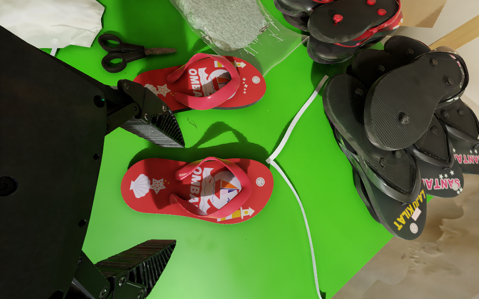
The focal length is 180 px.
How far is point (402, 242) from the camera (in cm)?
74.1
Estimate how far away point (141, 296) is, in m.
0.116
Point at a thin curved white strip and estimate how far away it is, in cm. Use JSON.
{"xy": [320, 84], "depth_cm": 30.2}
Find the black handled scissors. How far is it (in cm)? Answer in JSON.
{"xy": [134, 55], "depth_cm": 23.7}
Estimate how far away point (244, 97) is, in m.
0.242
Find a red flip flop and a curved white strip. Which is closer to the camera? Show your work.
Red flip flop: at (219, 202), depth ≈ 20.8 cm
Curved white strip: at (314, 265), depth ≈ 23.1 cm
Compare the depths: 20.8 < 23.1
Answer: red flip flop
